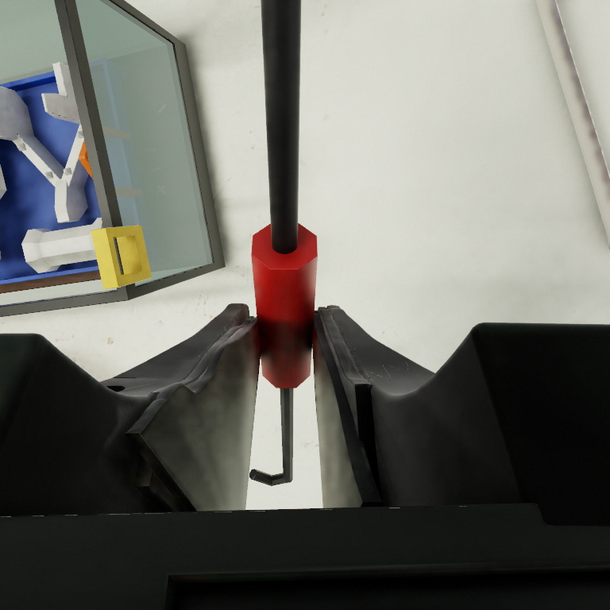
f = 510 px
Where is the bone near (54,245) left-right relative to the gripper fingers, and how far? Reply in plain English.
Looks like 0.145 m left.
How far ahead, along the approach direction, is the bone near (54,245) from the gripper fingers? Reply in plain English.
0.127 m in the pointing direction.
